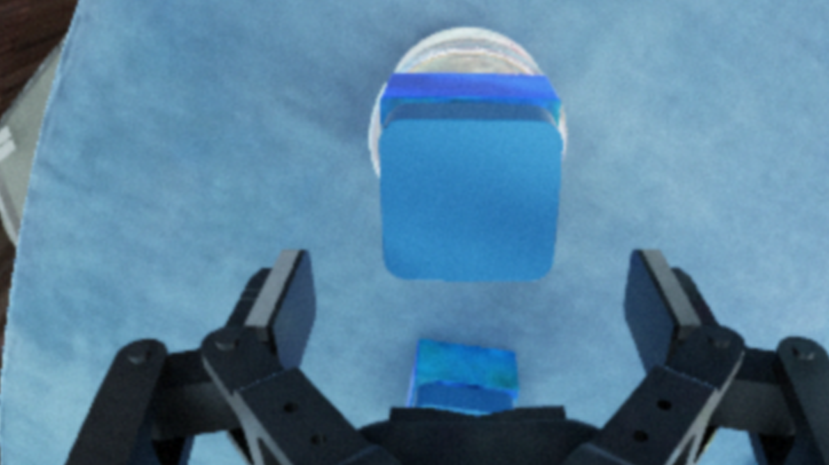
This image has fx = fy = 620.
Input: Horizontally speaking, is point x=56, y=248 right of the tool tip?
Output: No.
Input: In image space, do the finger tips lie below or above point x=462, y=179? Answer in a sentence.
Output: In the shot, the finger tips are below point x=462, y=179.
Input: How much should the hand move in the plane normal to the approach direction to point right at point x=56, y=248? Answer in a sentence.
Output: You'd move 27.3 cm left and 8.9 cm down.
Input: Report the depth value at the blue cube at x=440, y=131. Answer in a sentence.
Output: Its depth is about 19.2 cm.
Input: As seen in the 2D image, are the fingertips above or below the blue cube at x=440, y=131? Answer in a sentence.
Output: In the 2D image, the fingertips are below the blue cube at x=440, y=131.
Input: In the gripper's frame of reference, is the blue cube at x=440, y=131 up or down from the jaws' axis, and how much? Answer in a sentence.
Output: Move the gripper 2.7 cm up.
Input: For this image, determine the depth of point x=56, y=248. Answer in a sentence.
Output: The camera is 35.5 cm from point x=56, y=248.
